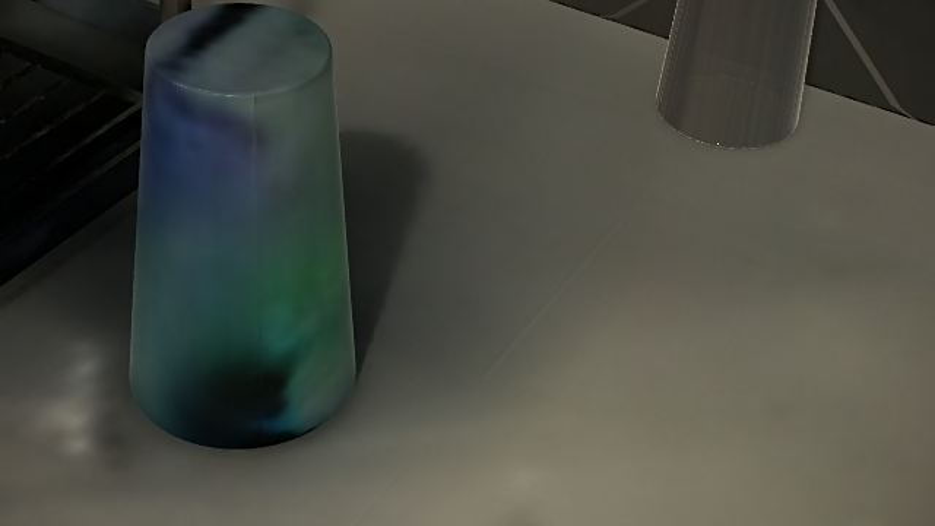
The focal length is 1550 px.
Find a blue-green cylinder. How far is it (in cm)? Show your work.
Position in the image: (249, 310)
Edge pixels: (136, 226), (346, 226)
Size in the image = 346 - 136 = 210 px
Actual size ≈ 6.9 cm
Distance from the camera = focal length × actual size / size in the image = 1550 × 6.9 / 210 = 50.9 cm
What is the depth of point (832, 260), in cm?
64.7
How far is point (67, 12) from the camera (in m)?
0.73
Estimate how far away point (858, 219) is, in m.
0.67
